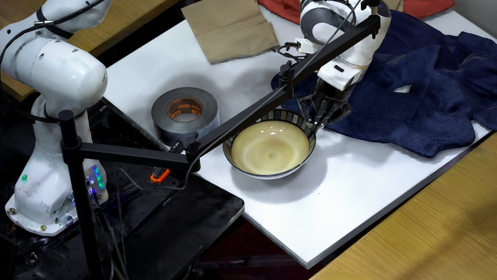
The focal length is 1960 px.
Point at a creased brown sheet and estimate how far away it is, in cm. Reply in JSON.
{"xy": [229, 21], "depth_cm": 457.9}
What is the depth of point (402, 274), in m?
4.017
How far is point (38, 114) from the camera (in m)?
3.887
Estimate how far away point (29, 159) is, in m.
4.200
